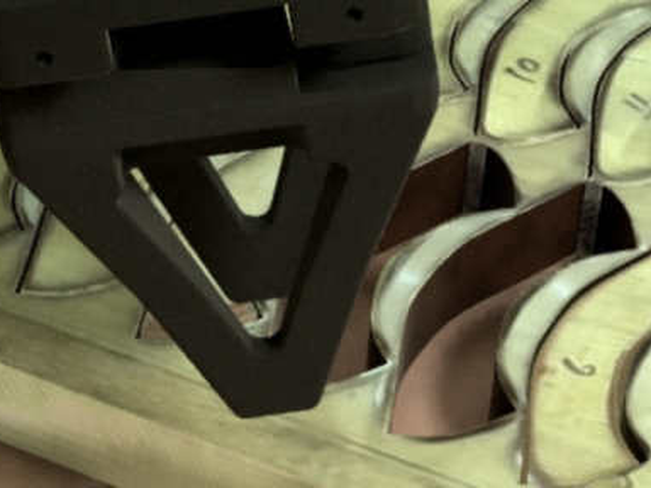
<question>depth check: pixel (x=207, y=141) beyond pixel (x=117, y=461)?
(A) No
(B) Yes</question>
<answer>(A)</answer>
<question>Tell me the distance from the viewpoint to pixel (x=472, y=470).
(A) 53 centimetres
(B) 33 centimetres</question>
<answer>(A)</answer>
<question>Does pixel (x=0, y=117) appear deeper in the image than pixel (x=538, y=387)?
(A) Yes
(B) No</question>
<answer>(B)</answer>
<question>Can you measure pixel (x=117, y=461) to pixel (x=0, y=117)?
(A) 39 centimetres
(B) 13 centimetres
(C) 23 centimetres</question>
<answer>(B)</answer>
